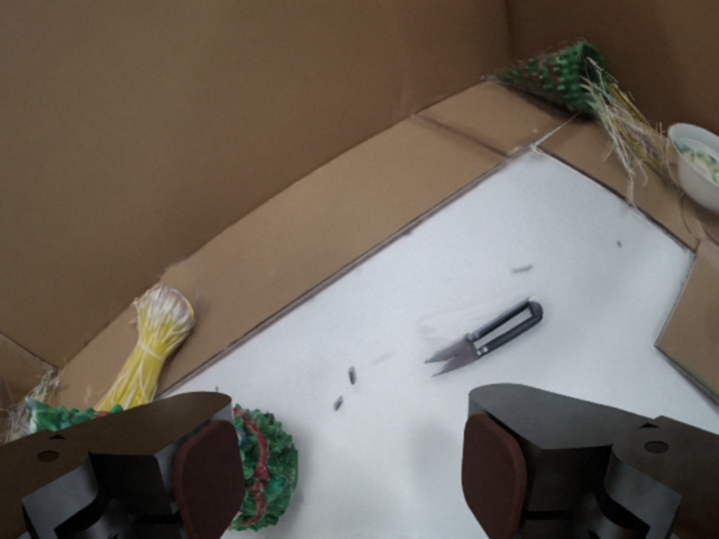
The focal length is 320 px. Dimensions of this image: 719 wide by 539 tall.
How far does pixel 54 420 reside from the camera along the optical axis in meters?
0.080

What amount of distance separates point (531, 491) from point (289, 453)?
20.0cm

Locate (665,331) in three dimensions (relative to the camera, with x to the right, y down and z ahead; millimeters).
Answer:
(234, 48, 161)

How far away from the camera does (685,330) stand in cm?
15.2

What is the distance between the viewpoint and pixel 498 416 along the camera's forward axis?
2.56 inches

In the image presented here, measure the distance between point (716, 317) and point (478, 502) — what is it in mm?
273

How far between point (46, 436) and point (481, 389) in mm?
113

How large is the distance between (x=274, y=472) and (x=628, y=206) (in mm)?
373

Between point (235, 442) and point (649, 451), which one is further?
point (235, 442)

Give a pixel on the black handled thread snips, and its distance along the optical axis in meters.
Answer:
(465, 343), 0.219 meters

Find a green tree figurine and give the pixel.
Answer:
[530, 75]

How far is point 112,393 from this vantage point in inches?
9.66

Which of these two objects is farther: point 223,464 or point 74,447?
point 223,464

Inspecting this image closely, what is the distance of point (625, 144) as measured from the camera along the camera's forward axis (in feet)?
0.872

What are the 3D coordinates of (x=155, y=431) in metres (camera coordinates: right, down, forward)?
(-0.046, 0.037, 0.055)

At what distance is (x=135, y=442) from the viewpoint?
48 mm

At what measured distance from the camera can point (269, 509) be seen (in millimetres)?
166

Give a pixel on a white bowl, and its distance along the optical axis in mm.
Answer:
(698, 181), 172 mm

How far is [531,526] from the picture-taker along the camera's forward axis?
0.043 metres
